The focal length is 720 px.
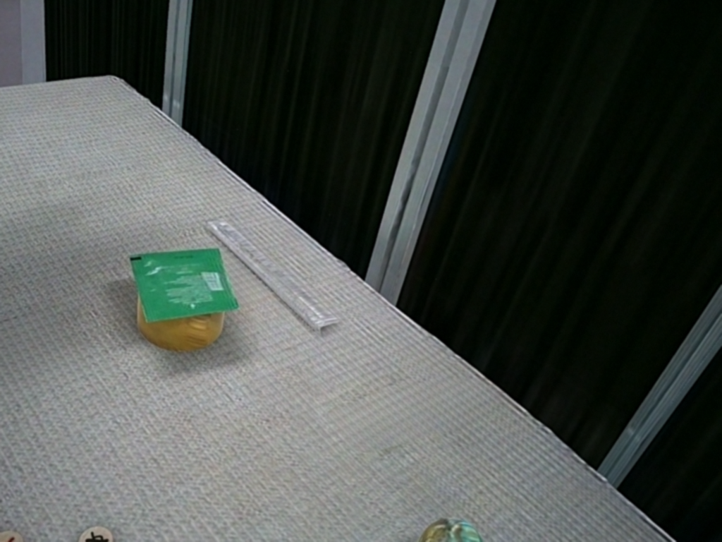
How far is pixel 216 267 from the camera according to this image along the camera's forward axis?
754 millimetres

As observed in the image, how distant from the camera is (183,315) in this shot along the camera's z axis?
2.258 ft

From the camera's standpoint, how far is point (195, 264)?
29.44 inches

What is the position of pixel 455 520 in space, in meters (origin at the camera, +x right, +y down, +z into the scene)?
(0.074, 0.195, 0.565)

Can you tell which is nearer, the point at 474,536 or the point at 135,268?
the point at 474,536

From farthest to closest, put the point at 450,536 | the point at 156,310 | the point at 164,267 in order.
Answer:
1. the point at 164,267
2. the point at 156,310
3. the point at 450,536

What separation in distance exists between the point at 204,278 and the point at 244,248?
136mm

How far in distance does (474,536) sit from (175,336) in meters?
0.34

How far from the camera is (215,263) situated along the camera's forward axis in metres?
0.76

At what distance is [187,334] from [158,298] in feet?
0.15

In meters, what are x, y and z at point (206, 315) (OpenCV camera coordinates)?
(-0.153, 0.044, 0.711)

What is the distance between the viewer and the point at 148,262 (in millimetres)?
736

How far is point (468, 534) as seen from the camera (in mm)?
553

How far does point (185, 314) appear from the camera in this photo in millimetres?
690

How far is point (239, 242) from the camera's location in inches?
34.30

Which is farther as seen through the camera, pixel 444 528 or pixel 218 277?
pixel 218 277
